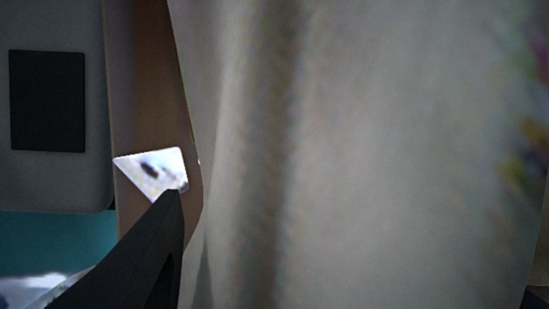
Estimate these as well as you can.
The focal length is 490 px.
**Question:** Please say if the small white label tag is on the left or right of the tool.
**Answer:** It's left for the small white label tag.

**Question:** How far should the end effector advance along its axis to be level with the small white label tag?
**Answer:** About 137 millimetres, forward only.

